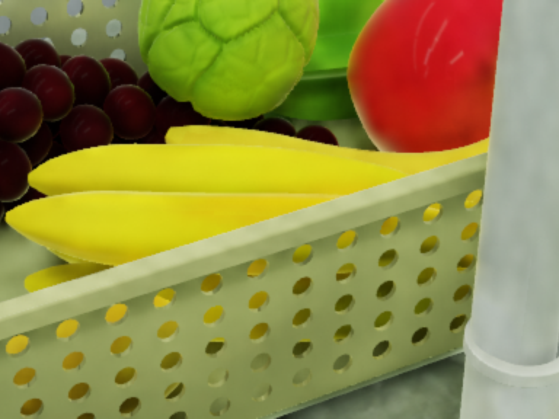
**ok so the spot at pixel (136, 106) and the spot at pixel (355, 349), which one is further away from the camera in this shot**
the spot at pixel (136, 106)

**Estimate the true distance between the spot at pixel (136, 106) and the spot at pixel (320, 384).**
142 mm

**Quick one: depth of the spot at pixel (320, 384)?**
523 mm

**Looking at this photo, what's the depth of the spot at pixel (488, 63)?**
577 mm

**The spot at pixel (248, 220) is how far from the camera?**
516 mm

**how far away is the spot at pixel (443, 200) from the camera in this shot**
497 mm

